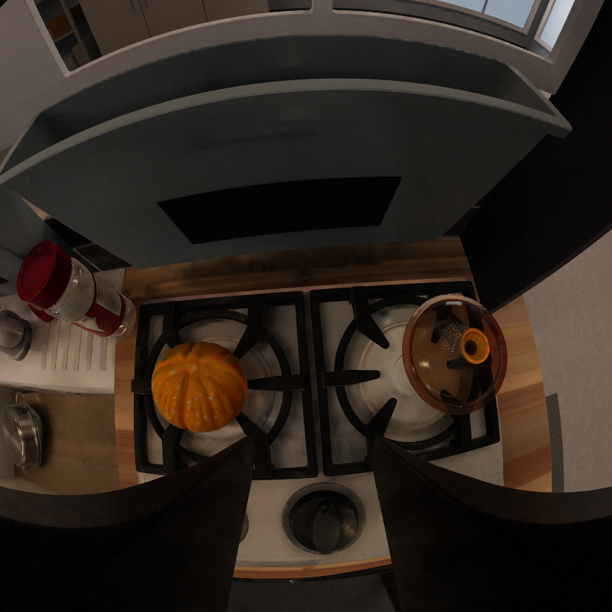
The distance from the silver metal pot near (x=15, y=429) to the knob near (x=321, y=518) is 41.0 cm.
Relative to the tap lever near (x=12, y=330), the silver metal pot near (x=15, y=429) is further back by 5.5 cm.
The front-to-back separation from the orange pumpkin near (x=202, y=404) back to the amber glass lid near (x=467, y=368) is 2.4 cm.
